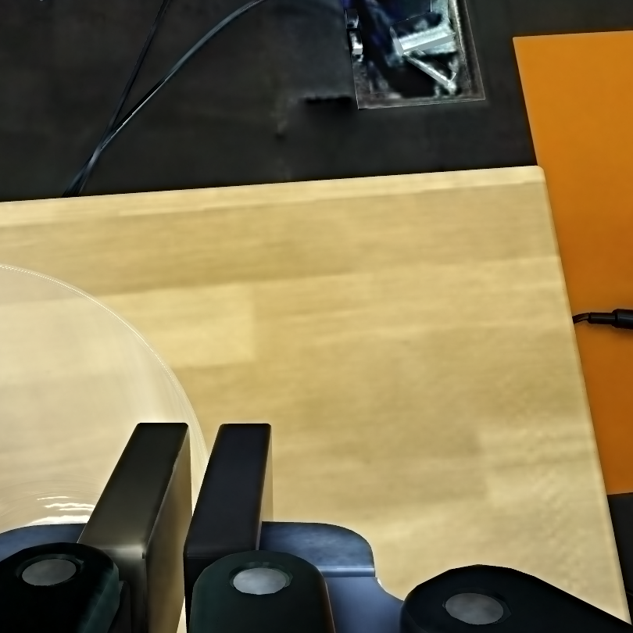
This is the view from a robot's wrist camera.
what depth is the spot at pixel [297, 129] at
Roughly 44.1 inches.
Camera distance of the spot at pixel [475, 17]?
It's 46.7 inches away.
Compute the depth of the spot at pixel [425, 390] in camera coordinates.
It's 11.1 inches away.
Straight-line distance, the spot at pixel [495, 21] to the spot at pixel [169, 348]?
My estimate is 40.9 inches.
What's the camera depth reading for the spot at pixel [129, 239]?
Close to 11.3 inches.
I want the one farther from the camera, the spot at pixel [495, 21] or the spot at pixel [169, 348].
The spot at pixel [495, 21] is further away.
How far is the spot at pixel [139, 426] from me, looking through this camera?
Around 4.6 inches.
